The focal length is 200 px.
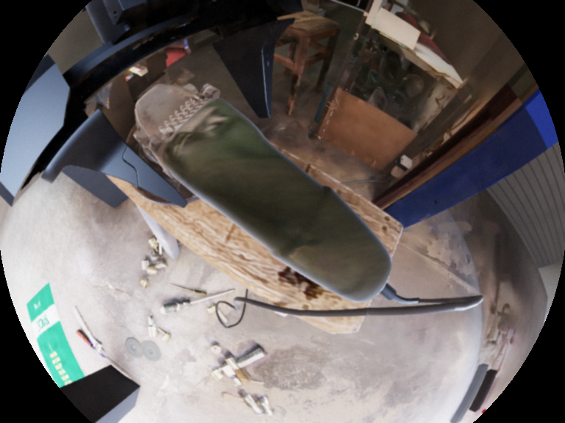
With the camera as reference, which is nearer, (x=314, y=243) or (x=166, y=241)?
(x=314, y=243)

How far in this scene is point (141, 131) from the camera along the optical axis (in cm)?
10.0

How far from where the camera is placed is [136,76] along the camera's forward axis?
0.154m

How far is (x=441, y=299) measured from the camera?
0.143 metres

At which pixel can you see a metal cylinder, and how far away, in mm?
(257,355), 469 mm

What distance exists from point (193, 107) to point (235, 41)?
5.6 centimetres

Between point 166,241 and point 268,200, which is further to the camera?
point 166,241

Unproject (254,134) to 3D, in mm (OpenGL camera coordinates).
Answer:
(-17, 48, -114)

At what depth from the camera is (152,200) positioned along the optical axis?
15.9cm

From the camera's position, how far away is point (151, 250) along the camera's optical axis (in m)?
0.528

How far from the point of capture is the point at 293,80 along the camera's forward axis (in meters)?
0.603

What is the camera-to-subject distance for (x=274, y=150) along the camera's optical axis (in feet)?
0.398

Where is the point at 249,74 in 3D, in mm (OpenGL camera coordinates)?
(-23, 95, -112)

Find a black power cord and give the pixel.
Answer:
(417, 309)

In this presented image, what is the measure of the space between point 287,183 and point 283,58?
0.687 meters

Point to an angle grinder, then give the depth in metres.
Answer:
[187, 140], 0.098 metres

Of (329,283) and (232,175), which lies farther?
(329,283)

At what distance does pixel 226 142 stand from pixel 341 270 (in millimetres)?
107

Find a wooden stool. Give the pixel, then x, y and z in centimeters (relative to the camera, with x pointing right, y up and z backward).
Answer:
(296, 33), at (4.2, 55.6, -43.3)

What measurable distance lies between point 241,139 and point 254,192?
0.033 m

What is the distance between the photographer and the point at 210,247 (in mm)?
178
